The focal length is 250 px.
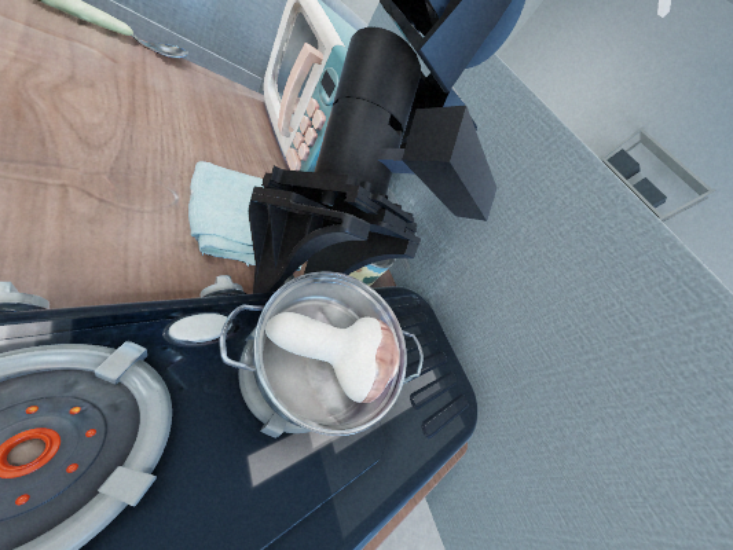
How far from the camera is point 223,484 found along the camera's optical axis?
0.430ft

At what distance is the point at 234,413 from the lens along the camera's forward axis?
0.148 metres

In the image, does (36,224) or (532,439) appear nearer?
(36,224)

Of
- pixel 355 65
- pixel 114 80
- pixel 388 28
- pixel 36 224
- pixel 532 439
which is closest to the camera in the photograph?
pixel 355 65

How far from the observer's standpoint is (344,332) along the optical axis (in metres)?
0.161

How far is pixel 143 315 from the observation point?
156 mm

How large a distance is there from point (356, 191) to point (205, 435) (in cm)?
14.9

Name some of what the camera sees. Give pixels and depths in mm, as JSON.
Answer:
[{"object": "green handled spoon", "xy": [98, 18], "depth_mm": 314}]

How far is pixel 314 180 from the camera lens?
171mm

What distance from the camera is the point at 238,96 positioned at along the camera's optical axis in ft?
1.312

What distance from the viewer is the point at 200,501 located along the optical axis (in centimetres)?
12.5

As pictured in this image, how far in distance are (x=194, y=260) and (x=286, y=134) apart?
0.720 feet

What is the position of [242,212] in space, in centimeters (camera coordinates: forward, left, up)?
(27.6, 12.2, 6.4)

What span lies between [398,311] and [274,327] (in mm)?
145

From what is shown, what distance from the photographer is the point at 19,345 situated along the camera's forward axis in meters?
0.126

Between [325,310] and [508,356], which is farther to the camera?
[508,356]

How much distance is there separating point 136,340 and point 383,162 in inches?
6.88

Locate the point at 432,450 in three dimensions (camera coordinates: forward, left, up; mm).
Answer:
(199, -56, -141)
